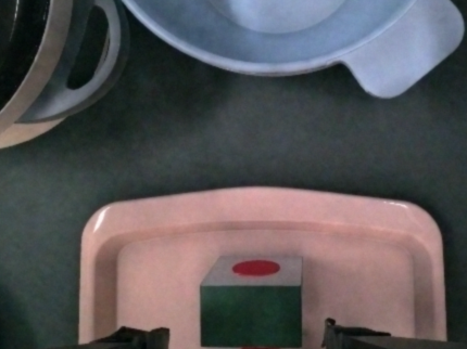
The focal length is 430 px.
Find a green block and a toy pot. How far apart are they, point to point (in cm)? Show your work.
Green block: pixel (249, 288), depth ≈ 14.8 cm
Toy pot: pixel (52, 98), depth ≈ 14.0 cm
Gap across the image ≈ 9.1 cm
Depth gap = 14.8 - 14.0 = 0.8 cm
Straight-line distance = sqrt(gap across the image^2 + depth gap^2) = sqrt(9.1^2 + 0.8^2) = 9.1 cm
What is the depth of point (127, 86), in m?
0.190
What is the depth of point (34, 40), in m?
0.128
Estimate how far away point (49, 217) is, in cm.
19.1
